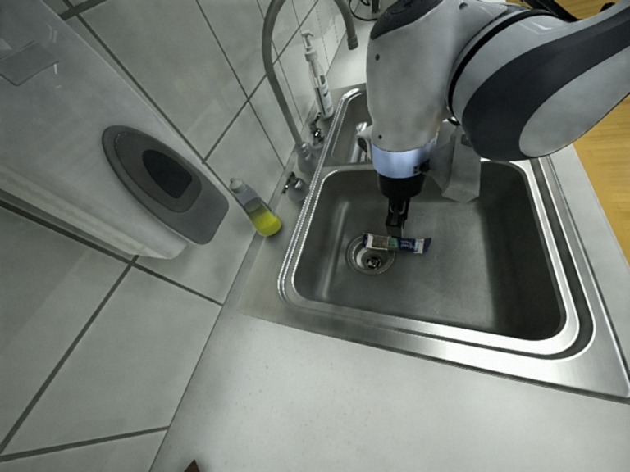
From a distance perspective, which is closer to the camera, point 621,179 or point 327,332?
point 327,332

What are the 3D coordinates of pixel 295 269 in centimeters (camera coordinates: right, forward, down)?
(-4.0, 46.8, 7.0)

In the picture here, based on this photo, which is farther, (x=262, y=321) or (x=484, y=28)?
(x=262, y=321)

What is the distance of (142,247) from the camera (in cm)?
25.2

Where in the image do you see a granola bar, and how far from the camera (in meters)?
(376,241), 0.568 meters

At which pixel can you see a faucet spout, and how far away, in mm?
(278, 92), 461 mm

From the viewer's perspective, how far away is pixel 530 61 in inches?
6.46

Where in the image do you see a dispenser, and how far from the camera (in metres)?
(197, 202), 0.265 metres

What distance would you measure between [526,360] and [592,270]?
167mm

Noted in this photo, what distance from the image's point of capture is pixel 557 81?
0.157 metres

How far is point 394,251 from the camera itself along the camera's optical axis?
0.558 meters

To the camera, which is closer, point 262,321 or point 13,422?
point 13,422

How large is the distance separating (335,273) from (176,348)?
1.162 feet

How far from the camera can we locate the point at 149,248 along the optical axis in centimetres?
25.1

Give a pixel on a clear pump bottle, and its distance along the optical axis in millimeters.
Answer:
(323,95), 668 millimeters

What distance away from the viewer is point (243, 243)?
507 millimetres

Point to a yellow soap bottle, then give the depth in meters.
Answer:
(262, 222), 0.486 meters

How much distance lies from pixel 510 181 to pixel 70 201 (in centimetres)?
68.1

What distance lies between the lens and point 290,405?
0.334 metres

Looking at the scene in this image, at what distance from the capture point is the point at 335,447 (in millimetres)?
294

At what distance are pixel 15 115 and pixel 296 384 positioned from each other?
40.9 centimetres

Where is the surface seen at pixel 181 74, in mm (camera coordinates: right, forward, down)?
(-210, 352, -256)
